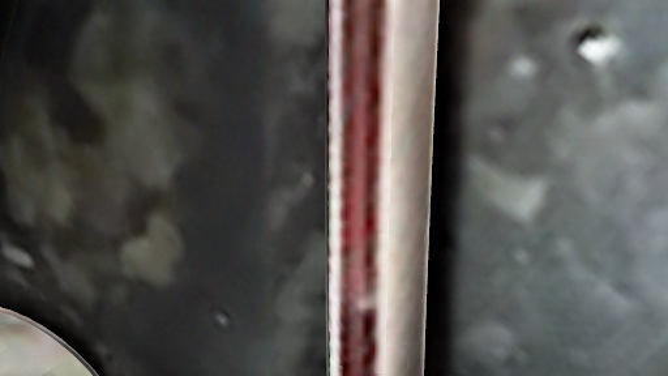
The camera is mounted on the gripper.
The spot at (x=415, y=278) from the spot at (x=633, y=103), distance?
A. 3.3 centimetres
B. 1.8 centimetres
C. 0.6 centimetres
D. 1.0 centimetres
A
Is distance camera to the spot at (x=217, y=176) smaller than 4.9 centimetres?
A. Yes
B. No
B
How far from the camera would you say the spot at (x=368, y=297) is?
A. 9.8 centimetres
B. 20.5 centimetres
A
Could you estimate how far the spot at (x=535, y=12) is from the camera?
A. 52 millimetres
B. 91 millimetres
B
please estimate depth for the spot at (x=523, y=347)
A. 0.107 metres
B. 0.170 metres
A
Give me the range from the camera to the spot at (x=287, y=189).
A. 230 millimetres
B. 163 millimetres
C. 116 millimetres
C
